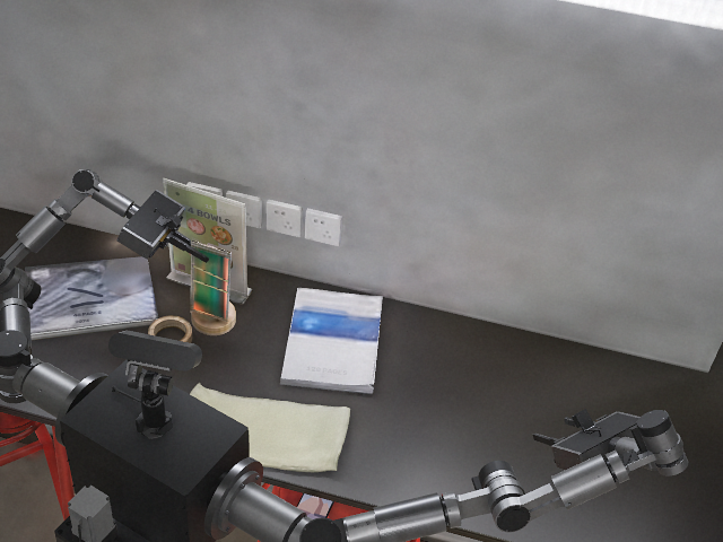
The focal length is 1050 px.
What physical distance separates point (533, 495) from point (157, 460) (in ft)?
2.125

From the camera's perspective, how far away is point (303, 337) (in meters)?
2.504

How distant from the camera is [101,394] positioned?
1.926 m

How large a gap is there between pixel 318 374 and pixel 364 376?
4.21 inches

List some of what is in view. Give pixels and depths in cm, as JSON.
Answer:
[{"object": "white book", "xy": [340, 337], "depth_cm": 251.2}]

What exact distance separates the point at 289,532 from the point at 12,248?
960 millimetres

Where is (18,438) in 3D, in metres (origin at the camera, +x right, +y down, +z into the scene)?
(-0.822, 0.402, 2.517)

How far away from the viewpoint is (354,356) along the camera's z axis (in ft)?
8.101

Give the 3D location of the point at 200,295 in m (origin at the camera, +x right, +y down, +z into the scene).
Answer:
(-0.365, 0.055, 2.383)

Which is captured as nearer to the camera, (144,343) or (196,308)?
(144,343)

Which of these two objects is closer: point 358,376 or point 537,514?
point 537,514

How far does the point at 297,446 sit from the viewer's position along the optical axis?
2287mm

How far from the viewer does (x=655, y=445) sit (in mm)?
1698

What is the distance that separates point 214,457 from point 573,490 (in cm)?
61.7

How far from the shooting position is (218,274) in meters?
2.327

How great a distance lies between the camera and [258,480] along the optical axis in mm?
1903

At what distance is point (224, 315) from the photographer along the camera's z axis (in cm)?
239.7

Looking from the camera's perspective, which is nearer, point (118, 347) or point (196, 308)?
point (118, 347)
